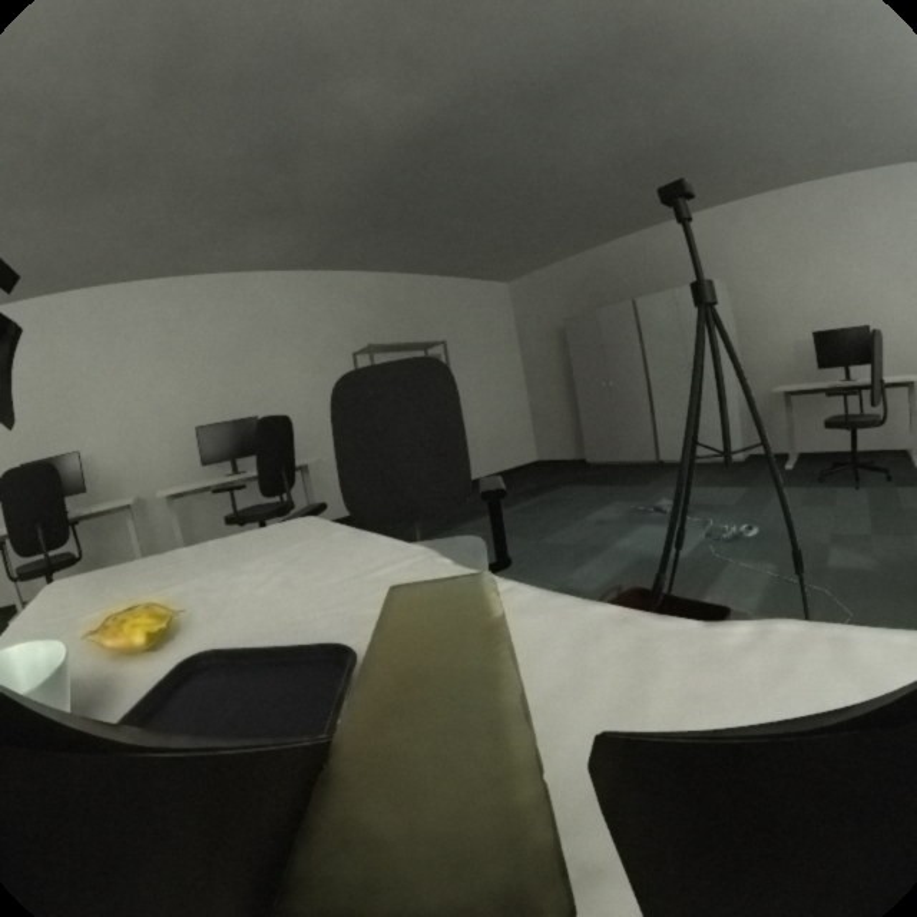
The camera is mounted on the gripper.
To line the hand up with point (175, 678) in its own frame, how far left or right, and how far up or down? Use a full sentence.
The sideways and vertical offset from the gripper's axis to point (175, 678) is 216 mm to the left and 128 mm down.
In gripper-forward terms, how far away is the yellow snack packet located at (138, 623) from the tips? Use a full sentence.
For the fingertips to be even with the yellow snack packet located at (138, 623), the arm must advance 202 mm.
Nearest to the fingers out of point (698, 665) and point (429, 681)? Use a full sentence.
Of point (429, 681) and point (698, 665), the fingertips are closer to point (429, 681).
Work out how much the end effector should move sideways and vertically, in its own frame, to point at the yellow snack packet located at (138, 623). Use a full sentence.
To line the gripper up with the yellow snack packet located at (138, 623) in its own frame, it should move 293 mm to the left and 121 mm down.
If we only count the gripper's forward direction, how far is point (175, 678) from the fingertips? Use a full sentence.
The fingertips would come level with point (175, 678) after a forward move of 151 mm.
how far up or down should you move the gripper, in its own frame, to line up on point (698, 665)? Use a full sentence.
In the gripper frame, the vertical correction needed to align with point (698, 665) is 76 mm down.
